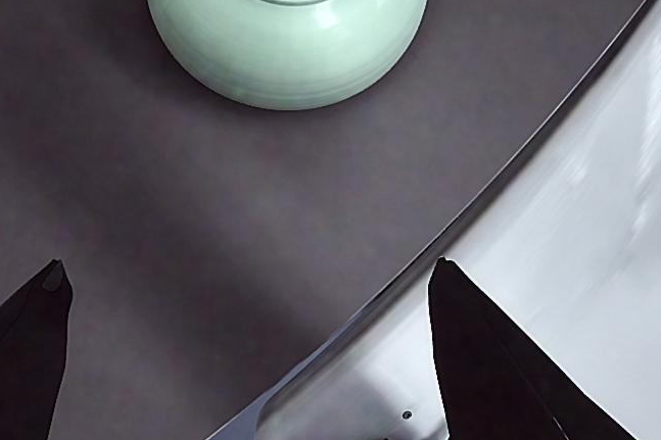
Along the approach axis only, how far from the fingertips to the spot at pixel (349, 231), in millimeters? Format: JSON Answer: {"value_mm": 111}
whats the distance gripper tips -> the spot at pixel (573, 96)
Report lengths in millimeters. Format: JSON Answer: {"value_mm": 234}
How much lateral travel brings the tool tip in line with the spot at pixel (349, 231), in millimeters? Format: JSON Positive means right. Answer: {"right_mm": 45}
